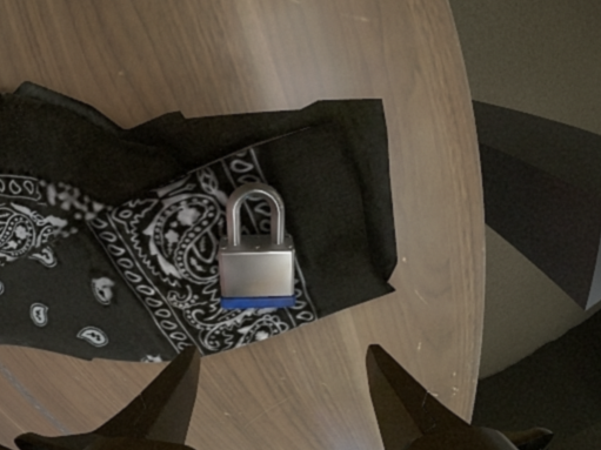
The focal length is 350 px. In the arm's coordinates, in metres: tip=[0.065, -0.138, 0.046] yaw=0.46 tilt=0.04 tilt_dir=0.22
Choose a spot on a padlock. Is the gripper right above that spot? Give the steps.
Padlock: pixel (264, 283)
Spot straight below the gripper: (277, 278)
Gap right in the image ≈ -0.008 m
Gap up in the image ≈ -0.003 m
Image right, in the arm's axes = (cos(yaw), sin(yaw)) = (cos(0.46), sin(0.46)) = (0.896, 0.444)
Image up, in the arm's axes = (-sin(yaw), cos(yaw)) = (-0.444, 0.896)
Move = gap right × image right + gap up × image up = -0.008 × (0.896, 0.444) + (-0.003) × (-0.444, 0.896) = (-0.006, -0.006) m
Target = tip + move = (0.065, -0.138) + (-0.006, -0.006) = (0.059, -0.144) m
Distance to move = √((-0.006)² + (-0.006)²) = 0.008 m
Lined up (within 0.02 m)? 0.008 < 0.02, so yes
